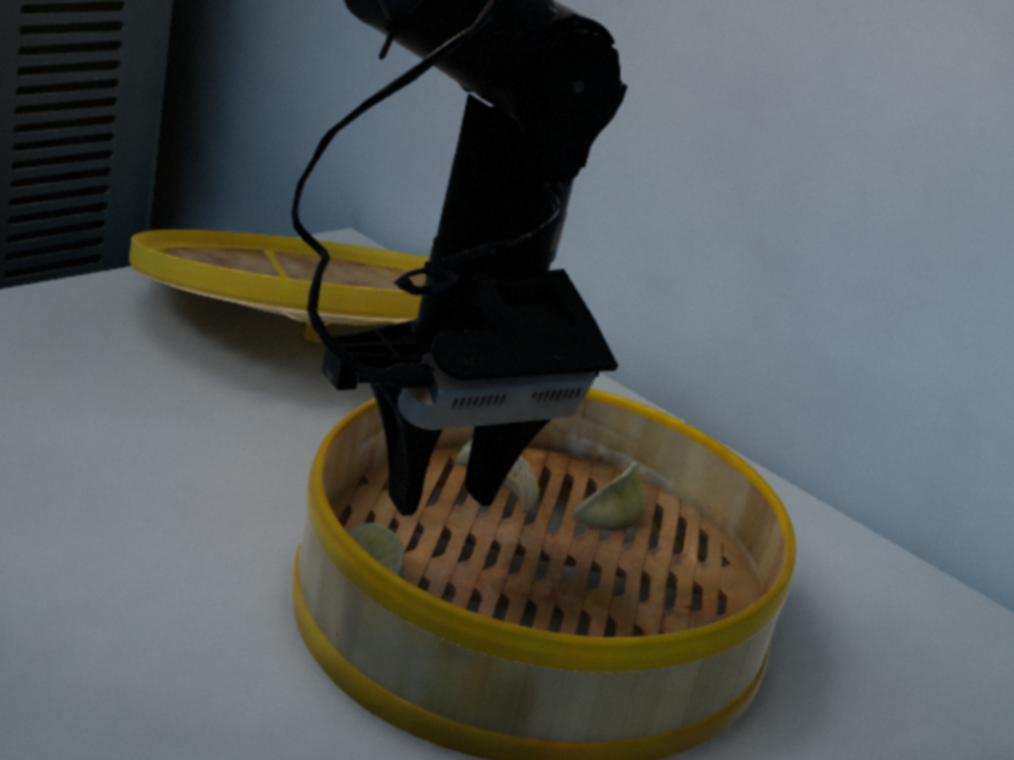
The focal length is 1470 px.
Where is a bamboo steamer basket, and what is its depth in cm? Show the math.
Pixel: (476, 712)
Endpoints: (302, 532), (778, 616)
Apparent size = √((778 - 302)² + (616 - 532)²) = 483 px
True size ≈ 23.5 cm
Distance from the camera = focal length · true size / apparent size = 1470 · 23.5 / 483 = 71.5 cm
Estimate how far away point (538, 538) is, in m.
0.814
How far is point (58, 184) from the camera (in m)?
1.186
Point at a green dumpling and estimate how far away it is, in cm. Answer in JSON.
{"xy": [625, 493], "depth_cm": 83.9}
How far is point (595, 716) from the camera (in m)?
0.680
